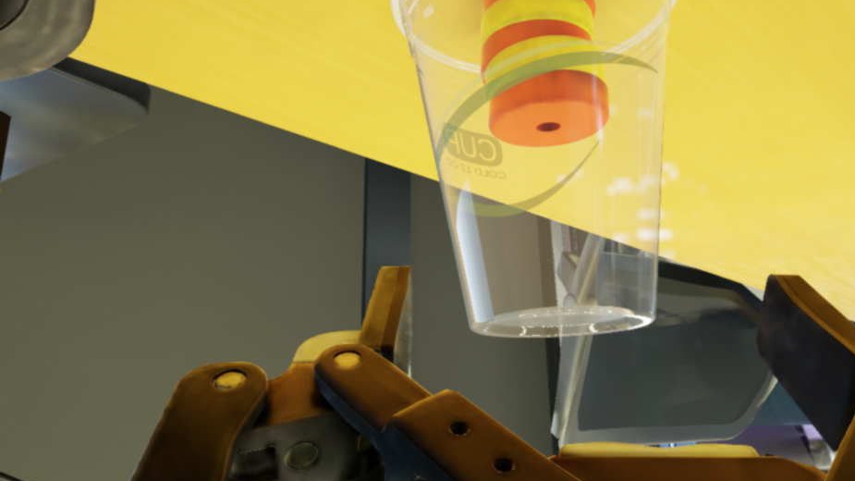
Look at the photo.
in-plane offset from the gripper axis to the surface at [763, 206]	right by 0.18 metres, then down by 0.08 metres
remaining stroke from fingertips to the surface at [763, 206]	0.28 metres
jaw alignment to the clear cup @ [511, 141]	left by 0.02 metres, then up by 0.04 metres
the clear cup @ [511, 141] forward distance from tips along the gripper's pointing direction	0.01 metres
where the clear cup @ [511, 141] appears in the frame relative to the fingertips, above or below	above
